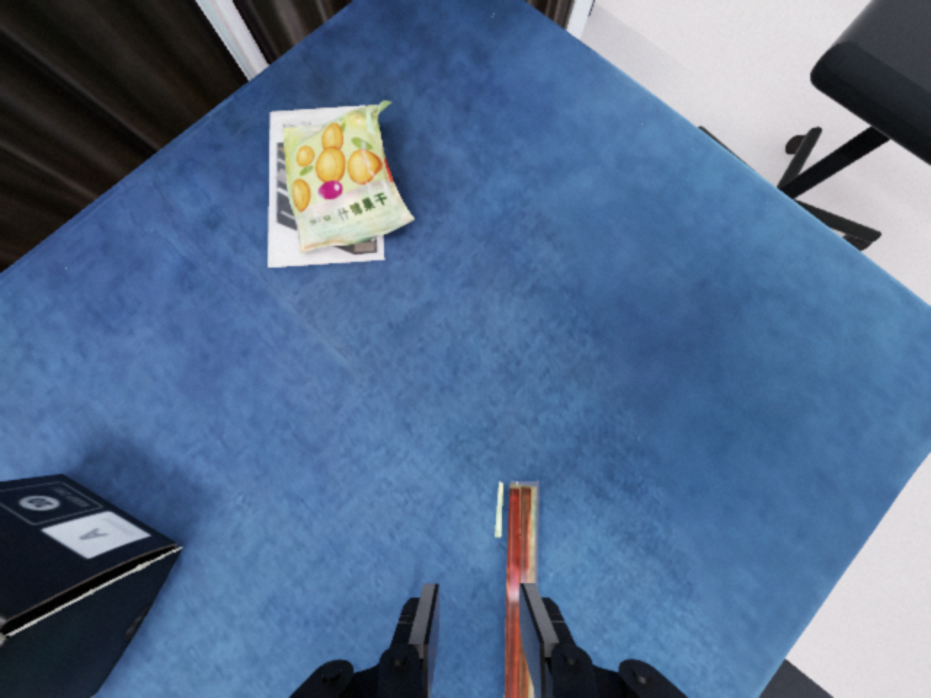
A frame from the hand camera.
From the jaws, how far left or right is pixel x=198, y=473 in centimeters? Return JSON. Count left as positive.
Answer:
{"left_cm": 19.3}
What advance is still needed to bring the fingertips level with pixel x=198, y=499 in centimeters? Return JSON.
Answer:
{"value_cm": 8.5}
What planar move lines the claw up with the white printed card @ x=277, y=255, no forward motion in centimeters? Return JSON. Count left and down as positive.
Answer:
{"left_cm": 15.3, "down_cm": -19.9}
